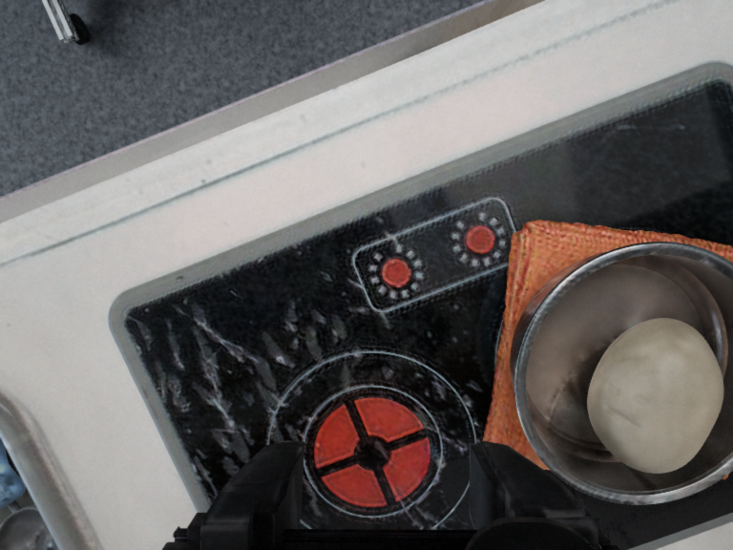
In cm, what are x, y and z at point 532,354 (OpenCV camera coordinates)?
(6.9, 3.3, 21.9)

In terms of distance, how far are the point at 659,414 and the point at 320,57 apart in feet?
2.514

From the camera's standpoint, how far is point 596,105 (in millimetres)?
213

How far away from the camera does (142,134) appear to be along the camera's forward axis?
32.75 inches

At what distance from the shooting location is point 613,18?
0.210m

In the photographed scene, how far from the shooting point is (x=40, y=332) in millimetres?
224

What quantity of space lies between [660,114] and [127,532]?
291 mm

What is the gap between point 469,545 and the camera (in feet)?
0.346

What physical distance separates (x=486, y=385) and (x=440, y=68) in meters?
0.133

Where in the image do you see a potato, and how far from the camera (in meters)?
(673, 398), 0.182 meters

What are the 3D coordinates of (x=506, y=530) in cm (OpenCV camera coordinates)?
(2.8, 5.1, 10.4)

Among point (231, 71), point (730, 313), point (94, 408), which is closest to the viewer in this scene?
point (730, 313)

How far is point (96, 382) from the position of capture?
0.745ft

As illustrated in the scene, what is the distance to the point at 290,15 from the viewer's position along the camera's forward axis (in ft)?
2.662

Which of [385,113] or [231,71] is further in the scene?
[231,71]

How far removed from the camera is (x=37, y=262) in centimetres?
22.0

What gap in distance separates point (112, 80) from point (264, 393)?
77.8 centimetres
